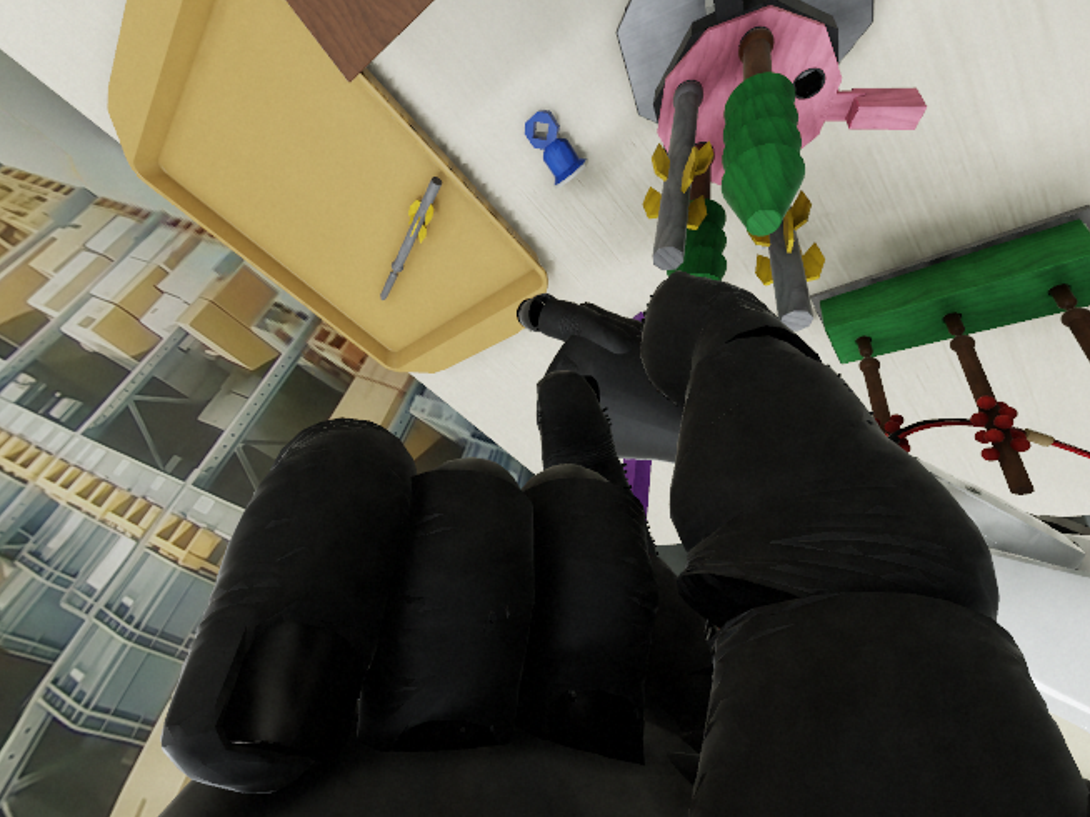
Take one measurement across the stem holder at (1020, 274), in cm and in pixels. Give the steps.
Actual span ~ 6.7 cm
Edges: (950, 250), (976, 332)
Apparent span = sqrt((976 - 950)**2 + (332 - 250)**2) = 86 px
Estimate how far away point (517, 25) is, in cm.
34.9
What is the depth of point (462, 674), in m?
0.048
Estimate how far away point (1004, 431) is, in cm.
31.6
